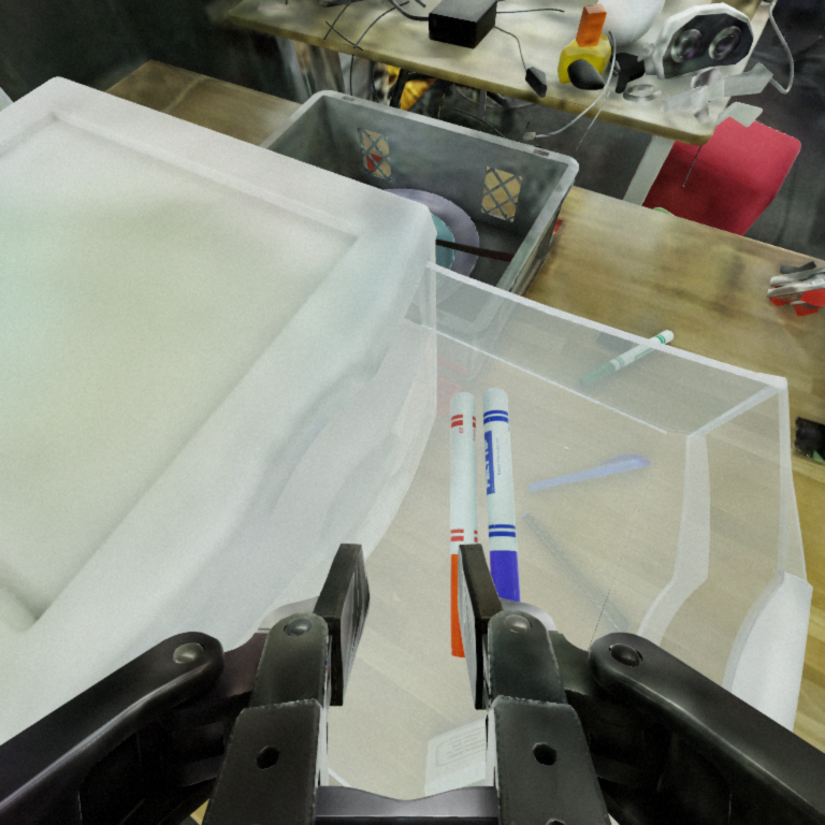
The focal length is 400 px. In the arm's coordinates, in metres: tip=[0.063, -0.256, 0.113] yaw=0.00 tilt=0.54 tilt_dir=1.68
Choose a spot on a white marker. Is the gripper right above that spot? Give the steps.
White marker: pixel (462, 420)
Spot straight below the gripper: (424, 583)
Error right in the picture ≈ 0.023 m
Error up in the picture ≈ 0.086 m
Picture right, in the arm's axes = (cos(yaw), sin(yaw)) = (cos(0.00), sin(0.00)) = (1.000, 0.000)
Picture up, in the arm's axes = (-sin(yaw), cos(yaw)) = (0.000, 1.000)
Move = error right × picture right + error up × picture up = 0.023 × (1.000, 0.000) + 0.086 × (0.000, 1.000) = (0.023, 0.086) m
New position = tip + move = (0.063, -0.256) + (0.023, 0.086) = (0.086, -0.170) m
Distance to move = √(0.023² + 0.086²) = 0.089 m
Lined up (within 0.02 m)? 0.089 ≥ 0.02, so no
